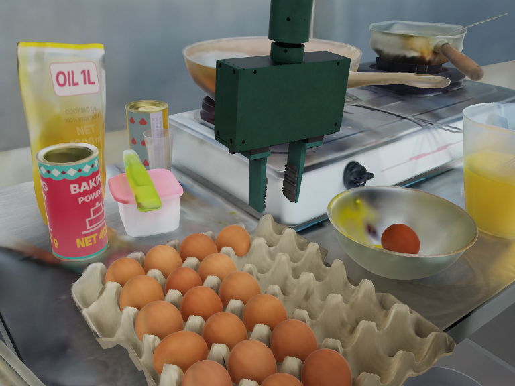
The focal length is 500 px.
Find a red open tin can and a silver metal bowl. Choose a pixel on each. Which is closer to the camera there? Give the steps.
Red open tin can: at (63, 180), depth ≈ 60.9 cm
Silver metal bowl: at (350, 209), depth ≈ 71.4 cm
Compare the depths: 60.9 < 71.4
Answer: red open tin can
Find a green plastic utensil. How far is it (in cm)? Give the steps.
Location: (145, 197)
Edges: (129, 184), (150, 177)
Size in pixels = √((150 − 129)² + (184 − 177)²) = 22 px
Real size ≈ 3.1 cm
Distance from the camera = focal length × real size / size in pixels = 500 × 3.1 / 22 = 70.5 cm
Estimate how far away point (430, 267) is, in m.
0.583
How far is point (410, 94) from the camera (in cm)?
104.8
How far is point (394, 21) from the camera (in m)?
1.177
